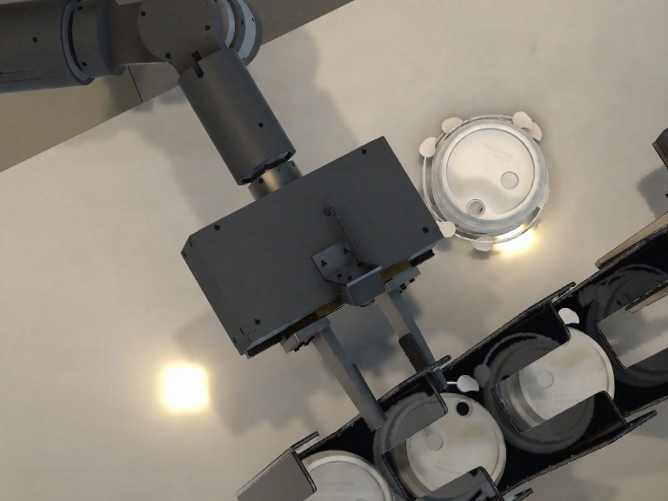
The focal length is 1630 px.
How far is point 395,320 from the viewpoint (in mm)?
1118

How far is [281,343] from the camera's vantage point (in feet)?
3.64

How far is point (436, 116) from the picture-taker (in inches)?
52.90

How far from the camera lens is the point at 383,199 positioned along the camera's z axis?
1116mm

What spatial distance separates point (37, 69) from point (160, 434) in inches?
12.73

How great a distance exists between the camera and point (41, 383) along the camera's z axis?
1338mm

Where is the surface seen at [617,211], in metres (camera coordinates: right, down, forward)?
(0.230, -0.031, 1.325)

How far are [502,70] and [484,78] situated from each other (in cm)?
1.6

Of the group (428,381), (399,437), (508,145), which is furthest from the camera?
(508,145)

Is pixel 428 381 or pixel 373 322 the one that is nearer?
pixel 428 381

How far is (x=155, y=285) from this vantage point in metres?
1.34

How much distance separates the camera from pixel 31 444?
4.372 feet

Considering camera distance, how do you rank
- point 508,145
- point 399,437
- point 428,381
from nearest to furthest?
point 428,381 < point 399,437 < point 508,145

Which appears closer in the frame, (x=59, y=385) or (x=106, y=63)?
(x=106, y=63)

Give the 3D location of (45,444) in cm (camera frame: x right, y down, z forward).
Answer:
(-23.5, 15.9, 133.2)

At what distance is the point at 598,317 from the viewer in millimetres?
1258

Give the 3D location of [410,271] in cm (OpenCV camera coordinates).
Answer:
(5.2, 1.4, 110.9)

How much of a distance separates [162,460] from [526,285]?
1.075 ft

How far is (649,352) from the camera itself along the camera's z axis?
130.9 cm

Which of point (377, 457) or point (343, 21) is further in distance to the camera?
point (343, 21)

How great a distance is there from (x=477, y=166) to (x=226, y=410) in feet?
0.93

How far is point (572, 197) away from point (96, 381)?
41.6 cm

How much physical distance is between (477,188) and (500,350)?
0.506 ft
